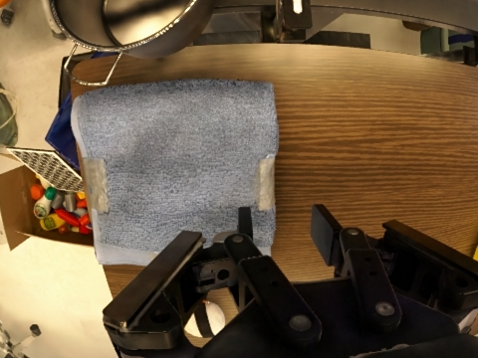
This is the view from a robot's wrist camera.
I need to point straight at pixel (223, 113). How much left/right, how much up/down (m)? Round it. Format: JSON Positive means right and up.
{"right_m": -0.03, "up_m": 0.06}

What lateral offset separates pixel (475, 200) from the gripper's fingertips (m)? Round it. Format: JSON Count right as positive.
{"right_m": 0.27}

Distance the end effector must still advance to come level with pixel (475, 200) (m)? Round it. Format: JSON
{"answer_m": 0.08}

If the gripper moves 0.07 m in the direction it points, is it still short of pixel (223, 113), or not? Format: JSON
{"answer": false}

